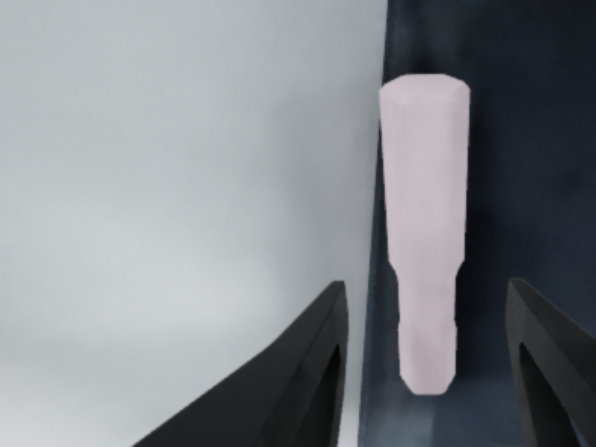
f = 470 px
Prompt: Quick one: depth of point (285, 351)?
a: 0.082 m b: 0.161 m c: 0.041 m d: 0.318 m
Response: a

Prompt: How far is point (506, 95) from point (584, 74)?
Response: 0.021 m

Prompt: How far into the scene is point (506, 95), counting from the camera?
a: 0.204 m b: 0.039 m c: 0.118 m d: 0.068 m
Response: c

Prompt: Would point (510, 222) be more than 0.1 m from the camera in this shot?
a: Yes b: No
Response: a

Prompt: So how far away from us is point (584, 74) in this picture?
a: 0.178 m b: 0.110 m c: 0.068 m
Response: b

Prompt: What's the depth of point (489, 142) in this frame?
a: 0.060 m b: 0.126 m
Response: b

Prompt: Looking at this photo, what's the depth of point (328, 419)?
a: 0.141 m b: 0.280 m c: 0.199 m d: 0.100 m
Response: d

